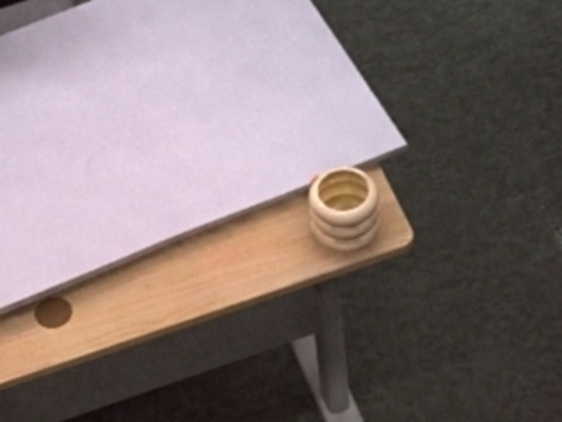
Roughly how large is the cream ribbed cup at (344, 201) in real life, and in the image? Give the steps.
True size ~ 12.9 cm
Endpoints: (344, 166), (344, 252)
Apparent size = 252 - 166 = 86 px
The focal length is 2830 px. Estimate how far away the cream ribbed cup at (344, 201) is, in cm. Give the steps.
Distance = focal length * true size / apparent size = 2830 * 12.9 / 86 = 424.5 cm
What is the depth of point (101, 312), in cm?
424.8
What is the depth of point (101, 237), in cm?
428.5
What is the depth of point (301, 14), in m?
4.53
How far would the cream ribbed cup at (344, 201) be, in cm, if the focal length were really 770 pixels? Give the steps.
Distance = focal length * true size / apparent size = 770 * 12.9 / 86 = 115.5 cm
